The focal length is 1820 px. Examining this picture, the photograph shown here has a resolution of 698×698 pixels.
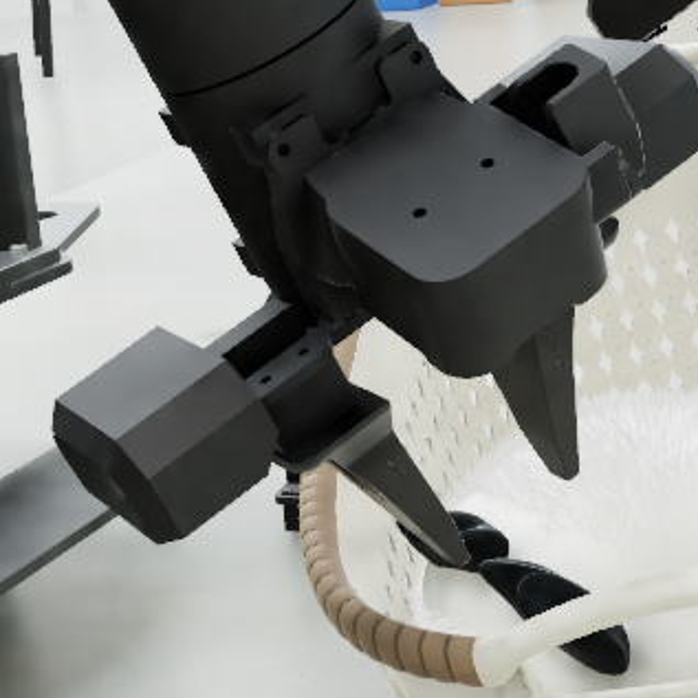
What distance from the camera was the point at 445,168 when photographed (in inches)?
16.32

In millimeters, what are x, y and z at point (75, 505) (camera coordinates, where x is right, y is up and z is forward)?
(-121, -69, 800)

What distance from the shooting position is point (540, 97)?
419 mm

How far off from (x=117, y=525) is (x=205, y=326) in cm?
41.9

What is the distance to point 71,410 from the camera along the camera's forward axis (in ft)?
1.489

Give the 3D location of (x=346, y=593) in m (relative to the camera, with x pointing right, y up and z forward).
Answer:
(-0.001, -0.067, 0.496)

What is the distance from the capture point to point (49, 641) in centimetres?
82.0

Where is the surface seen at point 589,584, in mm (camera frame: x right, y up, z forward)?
(71, -69, 537)

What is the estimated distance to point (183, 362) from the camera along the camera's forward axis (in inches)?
17.60

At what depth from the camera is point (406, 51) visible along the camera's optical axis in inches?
17.02

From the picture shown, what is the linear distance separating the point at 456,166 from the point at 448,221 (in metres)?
0.018

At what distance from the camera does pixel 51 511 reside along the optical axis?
793mm

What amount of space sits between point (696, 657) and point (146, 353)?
0.181m

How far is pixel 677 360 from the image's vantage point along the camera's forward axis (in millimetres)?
735

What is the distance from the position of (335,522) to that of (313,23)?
0.171m

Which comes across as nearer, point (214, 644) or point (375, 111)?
point (375, 111)

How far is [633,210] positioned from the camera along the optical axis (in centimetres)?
70.9

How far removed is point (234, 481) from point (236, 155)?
7.8 centimetres

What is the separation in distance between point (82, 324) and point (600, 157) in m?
1.033
